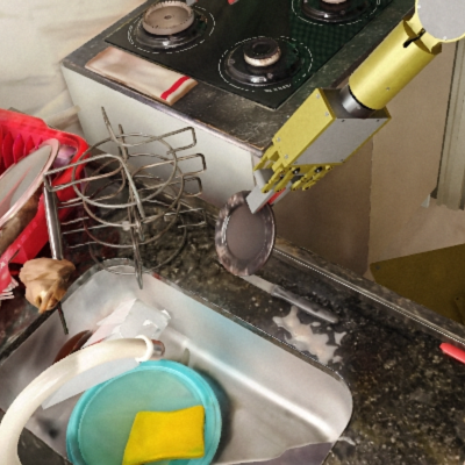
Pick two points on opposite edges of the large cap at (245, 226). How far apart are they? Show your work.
Actual size ~ 11.2 cm
Opposite edges: (245, 190), (245, 276)
Size in the image = 276 - 190 = 86 px
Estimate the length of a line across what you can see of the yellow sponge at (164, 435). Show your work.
Actual size ~ 10.9 cm
Opposite edges: (127, 439), (204, 431)
Size in the image = sqrt((204 - 127)**2 + (439 - 431)**2) = 77 px
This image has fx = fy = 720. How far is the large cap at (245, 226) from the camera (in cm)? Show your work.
Depth = focal length * actual size / size in the image = 720 * 11.2 / 86 = 93.8 cm
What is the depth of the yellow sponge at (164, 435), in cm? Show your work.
Depth = focal length * actual size / size in the image = 720 * 10.9 / 77 = 101.9 cm
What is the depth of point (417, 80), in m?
1.762
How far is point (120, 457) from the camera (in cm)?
97.1
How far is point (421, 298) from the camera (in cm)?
175.5
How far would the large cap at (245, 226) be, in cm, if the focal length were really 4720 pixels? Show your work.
Depth = focal length * actual size / size in the image = 4720 * 11.2 / 86 = 614.7 cm
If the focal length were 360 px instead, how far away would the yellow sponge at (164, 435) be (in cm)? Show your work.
Depth = focal length * actual size / size in the image = 360 * 10.9 / 77 = 51.0 cm
